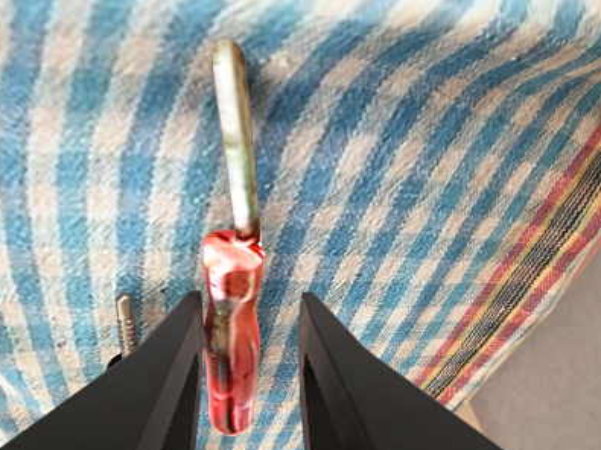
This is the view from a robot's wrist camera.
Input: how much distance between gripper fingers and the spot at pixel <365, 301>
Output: Distance is 39 mm.
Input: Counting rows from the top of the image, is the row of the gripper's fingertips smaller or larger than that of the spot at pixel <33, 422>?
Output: The row number is smaller for the gripper's fingertips.
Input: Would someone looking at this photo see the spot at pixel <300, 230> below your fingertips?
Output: No.
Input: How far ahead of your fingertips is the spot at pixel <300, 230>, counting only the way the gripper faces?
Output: Around 7 mm forward.
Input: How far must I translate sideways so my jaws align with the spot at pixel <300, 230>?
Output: Roughly 11 mm to the right for the spot at pixel <300, 230>.
